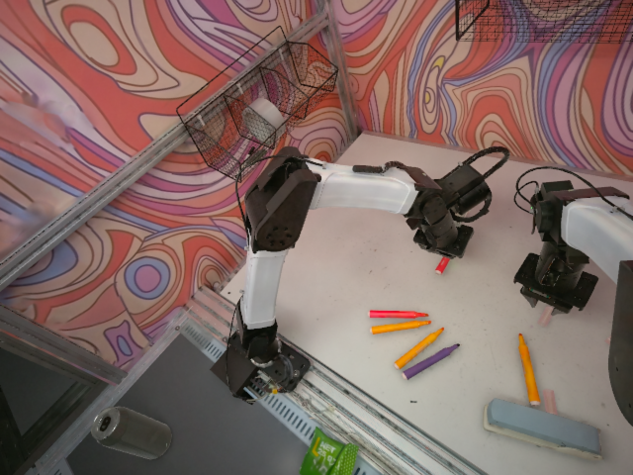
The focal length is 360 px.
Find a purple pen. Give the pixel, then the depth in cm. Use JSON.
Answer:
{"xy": [423, 366], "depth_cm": 65.2}

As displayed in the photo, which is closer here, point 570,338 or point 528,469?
point 528,469

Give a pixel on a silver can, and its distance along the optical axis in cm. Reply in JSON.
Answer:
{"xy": [107, 430], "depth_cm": 60.8}

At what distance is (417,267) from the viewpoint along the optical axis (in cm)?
80.6

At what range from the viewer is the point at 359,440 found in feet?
2.04

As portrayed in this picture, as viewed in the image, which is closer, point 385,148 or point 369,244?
point 369,244

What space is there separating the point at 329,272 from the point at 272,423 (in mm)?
348

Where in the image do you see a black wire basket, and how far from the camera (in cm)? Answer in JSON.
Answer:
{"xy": [456, 30], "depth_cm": 64.6}

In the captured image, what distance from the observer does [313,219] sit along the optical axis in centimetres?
100.5

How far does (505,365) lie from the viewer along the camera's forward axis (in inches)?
24.69

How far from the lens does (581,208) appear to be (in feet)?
1.31

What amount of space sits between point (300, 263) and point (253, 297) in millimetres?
333

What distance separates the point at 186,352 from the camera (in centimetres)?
84.7

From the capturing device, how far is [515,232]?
791 millimetres

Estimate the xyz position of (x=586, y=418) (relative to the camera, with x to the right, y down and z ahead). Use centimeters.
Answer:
(41.6, 27.8, 54.9)

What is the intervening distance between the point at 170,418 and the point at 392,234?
647 millimetres

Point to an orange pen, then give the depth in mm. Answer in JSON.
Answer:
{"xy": [423, 323], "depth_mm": 707}

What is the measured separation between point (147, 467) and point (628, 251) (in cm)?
84.2

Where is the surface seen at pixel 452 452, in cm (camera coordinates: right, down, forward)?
(22.2, 35.1, 58.0)

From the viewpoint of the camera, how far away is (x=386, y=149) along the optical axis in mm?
1107

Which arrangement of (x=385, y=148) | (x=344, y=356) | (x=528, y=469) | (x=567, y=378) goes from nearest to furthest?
(x=528, y=469) → (x=567, y=378) → (x=344, y=356) → (x=385, y=148)
